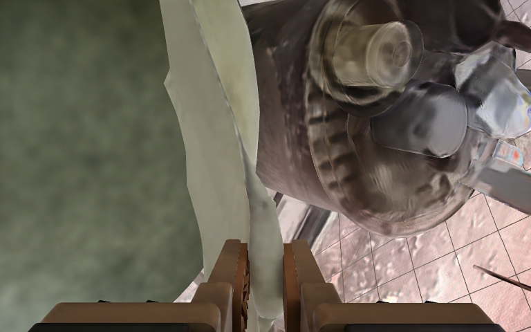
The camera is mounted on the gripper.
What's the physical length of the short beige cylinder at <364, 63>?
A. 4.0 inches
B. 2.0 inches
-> A
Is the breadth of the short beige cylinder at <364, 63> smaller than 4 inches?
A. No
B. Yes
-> B
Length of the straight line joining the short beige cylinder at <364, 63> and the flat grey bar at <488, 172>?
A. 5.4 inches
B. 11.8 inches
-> B
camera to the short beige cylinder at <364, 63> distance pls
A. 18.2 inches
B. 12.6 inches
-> A
